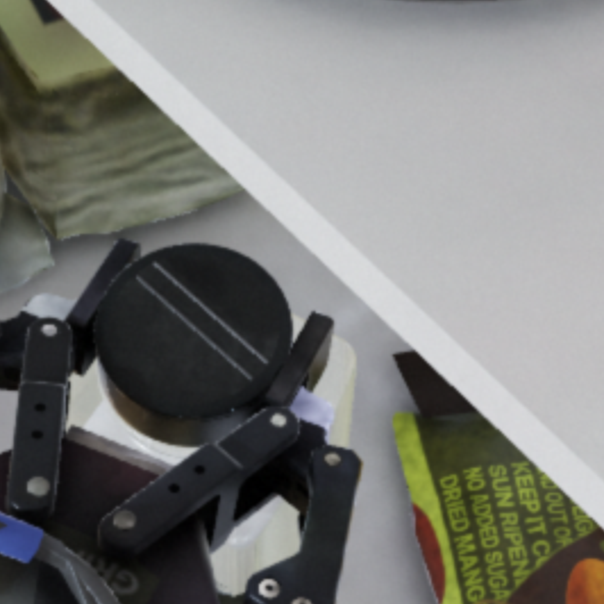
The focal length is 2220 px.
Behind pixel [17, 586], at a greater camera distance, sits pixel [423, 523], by 24.0 centimeters.
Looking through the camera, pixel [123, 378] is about 60.3 centimeters away.
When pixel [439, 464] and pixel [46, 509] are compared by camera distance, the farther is pixel [439, 464].
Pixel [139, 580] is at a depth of 55.5 centimeters.
